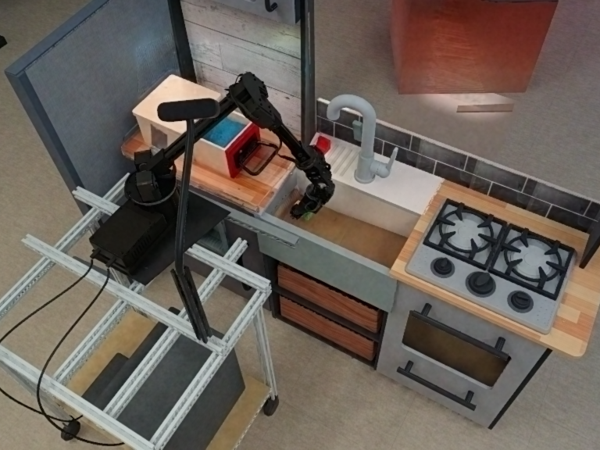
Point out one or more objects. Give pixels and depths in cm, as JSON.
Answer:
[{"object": "oven door", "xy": [423, 344], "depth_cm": 131.2}, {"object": "tap spout", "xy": [337, 105], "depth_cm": 114.3}, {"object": "wooden drawer", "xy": [233, 153], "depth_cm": 125.7}]

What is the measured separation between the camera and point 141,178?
1049 millimetres

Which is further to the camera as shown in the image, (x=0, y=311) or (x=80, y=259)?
(x=80, y=259)

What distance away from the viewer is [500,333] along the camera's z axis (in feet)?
3.617

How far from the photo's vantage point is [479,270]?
3.684 feet

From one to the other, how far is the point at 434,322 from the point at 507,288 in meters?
0.155

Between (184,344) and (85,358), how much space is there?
0.200 meters

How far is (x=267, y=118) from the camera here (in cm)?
96.5

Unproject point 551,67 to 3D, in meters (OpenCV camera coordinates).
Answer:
(1.041, -0.650, 2.331)

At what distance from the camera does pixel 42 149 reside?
2.135m

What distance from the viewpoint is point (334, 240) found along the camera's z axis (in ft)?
4.350

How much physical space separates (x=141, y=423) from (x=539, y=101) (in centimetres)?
188.9

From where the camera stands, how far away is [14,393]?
156.7cm

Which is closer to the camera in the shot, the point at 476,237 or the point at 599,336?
the point at 476,237

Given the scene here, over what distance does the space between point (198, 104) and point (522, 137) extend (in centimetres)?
160.4

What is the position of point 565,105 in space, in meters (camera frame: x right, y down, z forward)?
(1.031, -0.466, 2.193)

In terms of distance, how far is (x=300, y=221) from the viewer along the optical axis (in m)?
1.363

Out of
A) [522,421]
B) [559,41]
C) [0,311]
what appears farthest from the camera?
[559,41]
